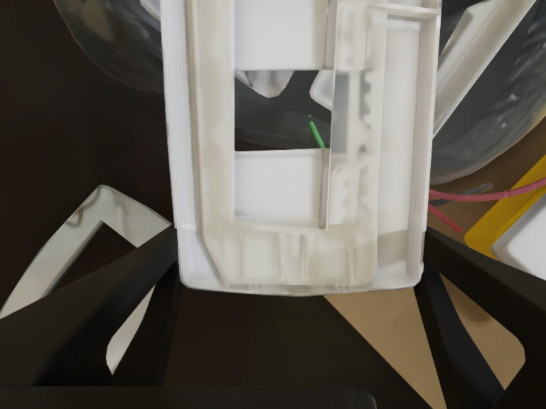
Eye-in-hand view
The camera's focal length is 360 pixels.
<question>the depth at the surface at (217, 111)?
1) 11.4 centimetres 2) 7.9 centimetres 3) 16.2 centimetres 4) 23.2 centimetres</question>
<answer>1</answer>
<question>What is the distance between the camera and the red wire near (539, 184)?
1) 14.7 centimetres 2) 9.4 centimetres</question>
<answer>1</answer>
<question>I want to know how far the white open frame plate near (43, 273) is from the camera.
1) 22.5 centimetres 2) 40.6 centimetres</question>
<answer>1</answer>
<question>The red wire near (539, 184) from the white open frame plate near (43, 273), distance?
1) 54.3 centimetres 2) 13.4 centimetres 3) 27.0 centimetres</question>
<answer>3</answer>
